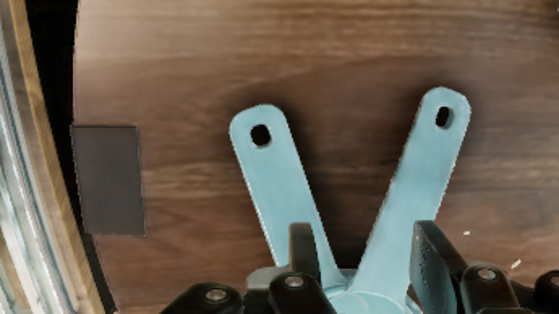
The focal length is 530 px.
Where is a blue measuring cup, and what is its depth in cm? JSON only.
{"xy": [274, 207], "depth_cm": 19.9}
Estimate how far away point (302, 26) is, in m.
0.19
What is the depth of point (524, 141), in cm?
21.5
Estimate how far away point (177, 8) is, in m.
0.18
